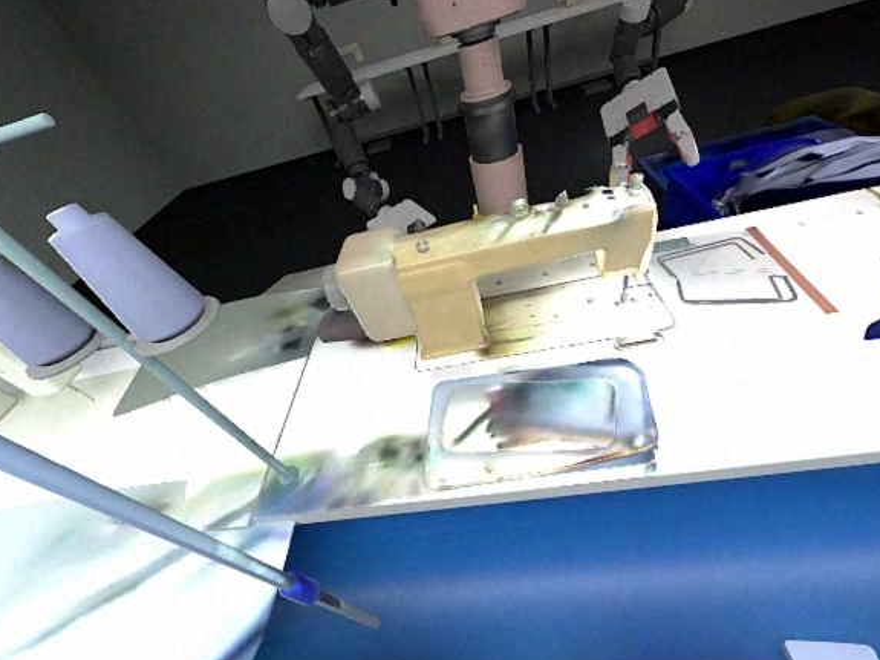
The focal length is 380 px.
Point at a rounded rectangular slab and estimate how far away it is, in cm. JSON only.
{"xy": [510, 467], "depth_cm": 52.8}
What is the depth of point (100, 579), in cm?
55.7
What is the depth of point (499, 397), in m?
0.595
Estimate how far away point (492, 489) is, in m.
0.525
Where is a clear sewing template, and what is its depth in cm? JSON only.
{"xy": [773, 291], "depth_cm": 64.0}
